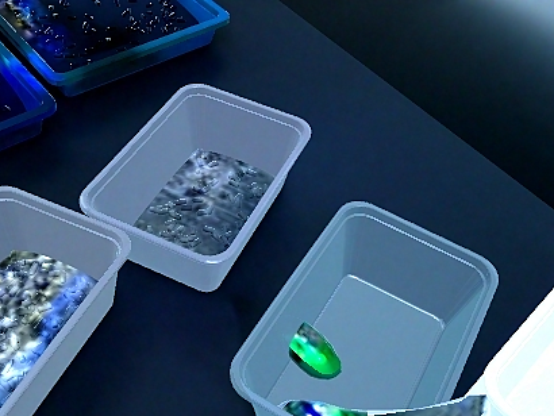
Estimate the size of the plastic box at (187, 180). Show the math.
Physical size: about 16.2 cm
Edges: (135, 263), (241, 97)
Apparent size = sqrt((241 - 135)^2 + (263 - 97)^2) = 197 px
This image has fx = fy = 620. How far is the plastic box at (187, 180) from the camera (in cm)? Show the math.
Depth = focal length * physical size / apparent size = 620 * 16.2 / 197 = 51.0 cm
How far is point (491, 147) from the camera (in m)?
0.592
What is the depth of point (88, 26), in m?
0.631
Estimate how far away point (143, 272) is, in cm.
46.6
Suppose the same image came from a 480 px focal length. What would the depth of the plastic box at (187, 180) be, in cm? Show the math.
Depth = focal length * physical size / apparent size = 480 * 16.2 / 197 = 39.5 cm
